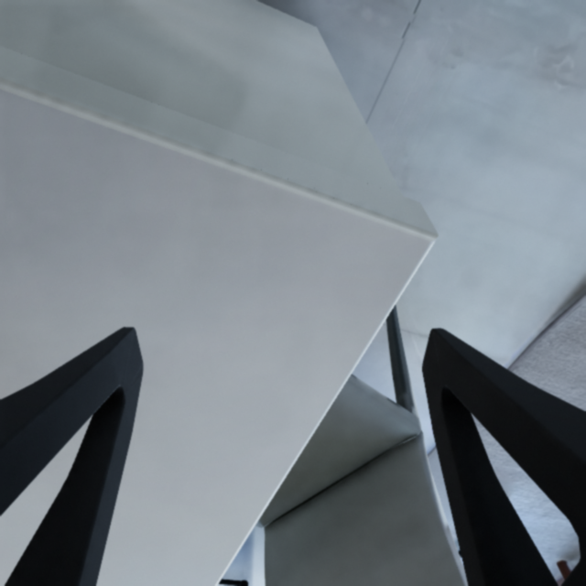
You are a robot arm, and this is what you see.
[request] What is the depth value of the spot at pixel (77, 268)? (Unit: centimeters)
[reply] 23 centimeters.
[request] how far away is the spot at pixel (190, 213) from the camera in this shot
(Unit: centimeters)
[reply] 21 centimeters.
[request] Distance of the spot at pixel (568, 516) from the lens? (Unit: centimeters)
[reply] 6 centimeters.
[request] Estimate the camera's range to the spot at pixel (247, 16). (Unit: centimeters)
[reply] 68 centimeters.
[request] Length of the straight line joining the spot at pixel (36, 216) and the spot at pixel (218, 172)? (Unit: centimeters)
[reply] 9 centimeters.
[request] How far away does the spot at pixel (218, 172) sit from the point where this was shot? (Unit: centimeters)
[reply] 20 centimeters.
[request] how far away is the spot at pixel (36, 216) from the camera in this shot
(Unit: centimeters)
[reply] 21 centimeters.
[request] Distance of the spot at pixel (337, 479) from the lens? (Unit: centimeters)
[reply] 90 centimeters.
